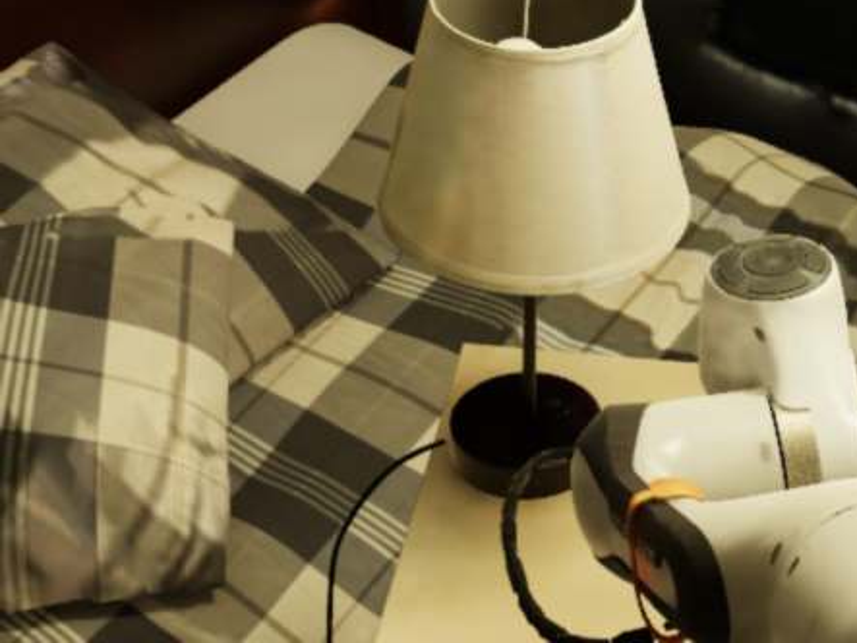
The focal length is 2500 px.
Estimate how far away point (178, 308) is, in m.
2.515
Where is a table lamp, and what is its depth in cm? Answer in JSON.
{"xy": [498, 173], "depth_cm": 169.2}
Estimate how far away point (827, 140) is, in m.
3.576
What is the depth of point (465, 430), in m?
1.929
